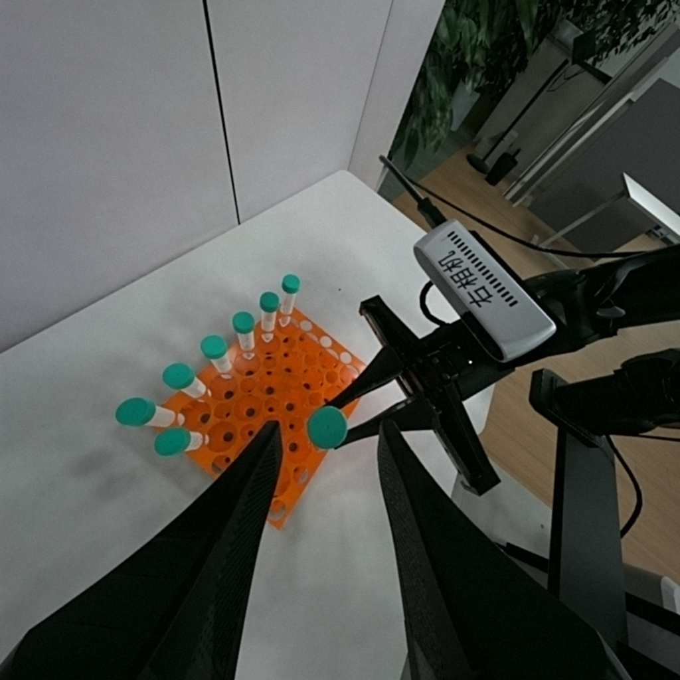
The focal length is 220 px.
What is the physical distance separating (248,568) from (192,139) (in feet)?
1.347

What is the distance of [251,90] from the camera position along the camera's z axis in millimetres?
291

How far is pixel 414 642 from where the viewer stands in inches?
2.14

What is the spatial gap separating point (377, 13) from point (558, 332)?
63.3 centimetres

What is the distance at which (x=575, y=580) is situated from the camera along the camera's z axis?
0.991ft

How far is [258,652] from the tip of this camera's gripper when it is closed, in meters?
0.296

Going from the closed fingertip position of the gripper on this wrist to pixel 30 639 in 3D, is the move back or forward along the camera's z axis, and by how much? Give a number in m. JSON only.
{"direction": "back", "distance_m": 0.068}

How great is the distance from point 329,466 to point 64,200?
0.416 metres

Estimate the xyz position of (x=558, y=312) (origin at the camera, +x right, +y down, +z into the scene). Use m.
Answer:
(0.177, -0.022, 0.177)

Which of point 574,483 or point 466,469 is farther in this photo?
point 574,483

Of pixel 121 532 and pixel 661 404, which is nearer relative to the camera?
pixel 121 532

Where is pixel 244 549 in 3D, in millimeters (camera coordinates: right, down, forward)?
(-28, 61, 64)

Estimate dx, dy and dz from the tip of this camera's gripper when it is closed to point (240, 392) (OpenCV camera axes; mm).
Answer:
(-109, 17, 147)

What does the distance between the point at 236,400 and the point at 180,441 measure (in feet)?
0.259

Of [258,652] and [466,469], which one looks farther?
[258,652]

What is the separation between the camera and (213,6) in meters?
0.216

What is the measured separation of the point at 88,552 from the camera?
0.206 meters

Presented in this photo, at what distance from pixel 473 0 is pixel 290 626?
4.804 ft

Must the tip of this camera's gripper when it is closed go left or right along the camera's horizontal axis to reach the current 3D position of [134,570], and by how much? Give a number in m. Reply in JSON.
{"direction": "left", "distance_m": 0.035}

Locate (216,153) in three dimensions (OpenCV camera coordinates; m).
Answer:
(-0.173, -0.261, 0.304)

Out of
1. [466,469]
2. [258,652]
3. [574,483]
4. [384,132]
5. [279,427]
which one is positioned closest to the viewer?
[279,427]

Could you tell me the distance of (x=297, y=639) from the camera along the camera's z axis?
8.87 inches

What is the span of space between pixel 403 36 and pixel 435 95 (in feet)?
1.130

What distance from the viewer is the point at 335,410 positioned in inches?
4.34

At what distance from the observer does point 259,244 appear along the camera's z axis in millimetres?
407

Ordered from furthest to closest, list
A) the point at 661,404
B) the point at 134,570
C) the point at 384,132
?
the point at 384,132, the point at 661,404, the point at 134,570

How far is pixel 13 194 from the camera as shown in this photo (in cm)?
19.2
